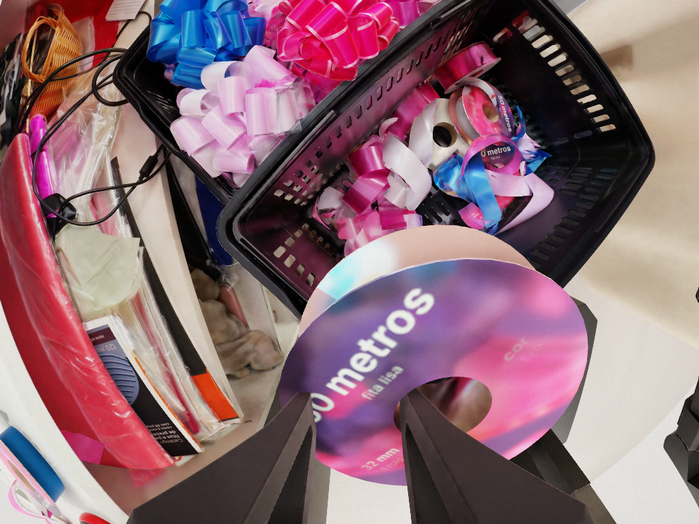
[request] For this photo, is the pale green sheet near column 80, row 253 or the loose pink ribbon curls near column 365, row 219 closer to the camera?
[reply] That's the pale green sheet.
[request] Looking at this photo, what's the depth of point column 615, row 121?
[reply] Estimated at 24.1 cm.
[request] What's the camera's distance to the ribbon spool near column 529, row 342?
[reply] About 7.9 cm from the camera.
